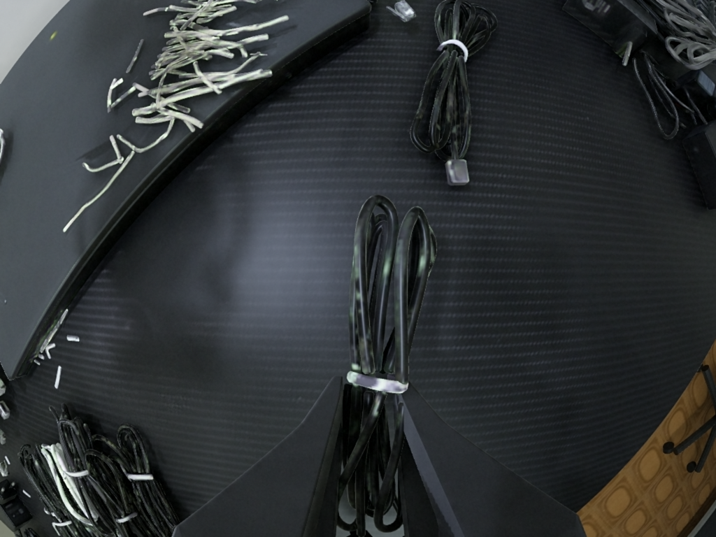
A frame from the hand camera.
estimated depth of the white bundled cable at column 59, row 456 (cm): 14.8
the black tied cable at column 80, row 433 depth from viewpoint (cm): 15.2
pixel column 96, row 427 depth value (cm): 16.6
depth of pixel column 42, row 91 (cm): 14.8
pixel column 231, row 237 observed depth (cm): 16.7
d(the black tied cable at column 80, row 433, the white bundled cable at column 59, row 456) (cm): 4.1
